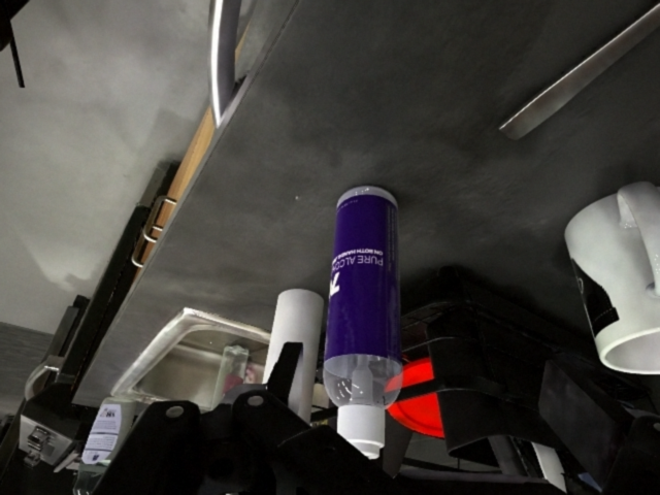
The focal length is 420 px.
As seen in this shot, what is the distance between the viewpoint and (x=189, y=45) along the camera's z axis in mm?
1148

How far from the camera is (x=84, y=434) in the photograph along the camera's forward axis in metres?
0.99

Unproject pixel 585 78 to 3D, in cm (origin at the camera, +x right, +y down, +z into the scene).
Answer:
(13.7, -9.1, 22.3)

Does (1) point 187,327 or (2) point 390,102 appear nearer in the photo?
(2) point 390,102

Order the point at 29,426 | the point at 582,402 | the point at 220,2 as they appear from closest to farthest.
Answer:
the point at 582,402 → the point at 220,2 → the point at 29,426

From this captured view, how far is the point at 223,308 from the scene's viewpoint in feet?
1.66

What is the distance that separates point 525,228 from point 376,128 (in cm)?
16.0

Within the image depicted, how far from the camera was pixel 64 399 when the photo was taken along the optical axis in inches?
39.49

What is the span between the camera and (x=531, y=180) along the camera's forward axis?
29.5 cm

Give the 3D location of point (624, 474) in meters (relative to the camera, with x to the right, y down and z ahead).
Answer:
(0.055, 0.043, 0.078)

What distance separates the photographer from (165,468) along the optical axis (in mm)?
81

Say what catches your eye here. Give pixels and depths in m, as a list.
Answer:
- black dish rack (419, 392): 0.312 m
- purple bottle (371, 381): 0.227 m
- thin utensil (637, 30): 0.201 m

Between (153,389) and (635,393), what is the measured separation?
0.88 meters

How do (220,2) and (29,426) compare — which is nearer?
(220,2)

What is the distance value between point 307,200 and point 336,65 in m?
0.12

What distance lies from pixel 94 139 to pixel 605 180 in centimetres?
159.1

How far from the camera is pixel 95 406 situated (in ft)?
3.35

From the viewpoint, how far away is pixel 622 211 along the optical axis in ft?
0.91
